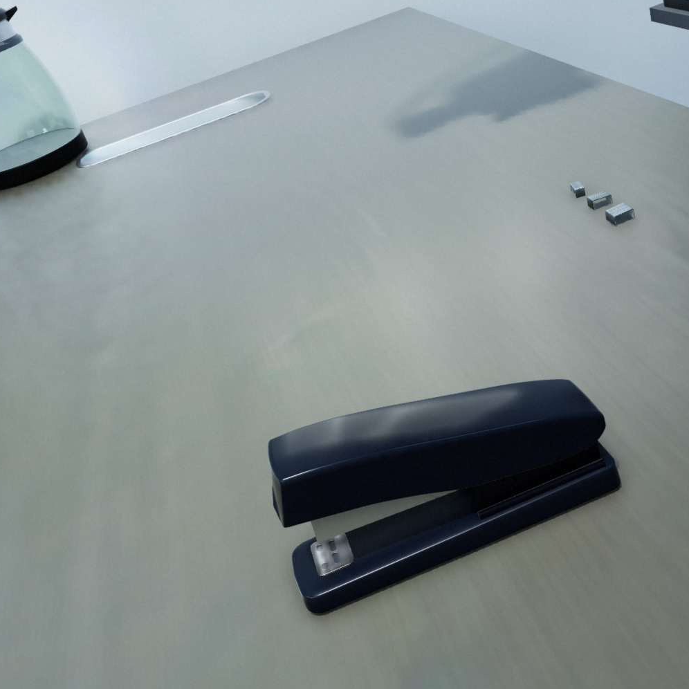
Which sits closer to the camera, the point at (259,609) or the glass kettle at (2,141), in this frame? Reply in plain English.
Should be the point at (259,609).
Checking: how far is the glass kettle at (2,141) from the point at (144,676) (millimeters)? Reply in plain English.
Straight line: 751 mm.
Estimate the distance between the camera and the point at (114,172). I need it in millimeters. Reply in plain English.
That's 869 mm.
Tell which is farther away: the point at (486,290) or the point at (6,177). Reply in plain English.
The point at (6,177) is more distant.
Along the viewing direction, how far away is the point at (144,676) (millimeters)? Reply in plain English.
The depth is 301 mm.
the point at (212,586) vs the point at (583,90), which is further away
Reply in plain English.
I think the point at (583,90).
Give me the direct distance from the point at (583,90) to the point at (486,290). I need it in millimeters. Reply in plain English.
Looks like 295 mm.
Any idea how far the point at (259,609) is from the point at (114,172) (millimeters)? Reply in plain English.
Just about 653 mm.
